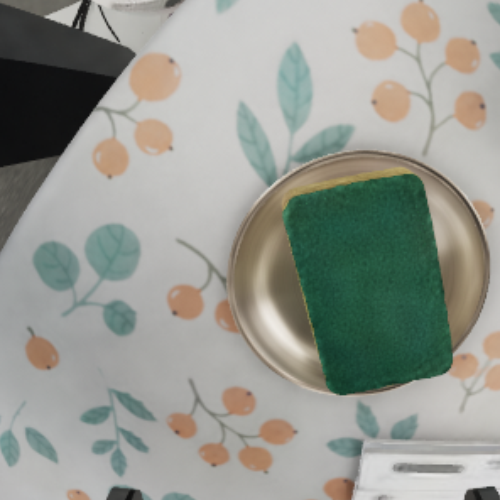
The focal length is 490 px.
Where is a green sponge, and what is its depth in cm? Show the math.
Position in the image: (365, 345)
Edges: (348, 176), (392, 385)
Span in the image = √((392 - 348)² + (385 - 176)²) = 214 px
Real span ≈ 10.8 cm
Depth = focal length × real span / span in the image = 490 × 10.8 / 214 = 24.7 cm
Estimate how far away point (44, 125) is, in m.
0.516
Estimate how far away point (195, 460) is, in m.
0.299
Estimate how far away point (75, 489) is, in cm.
31.1
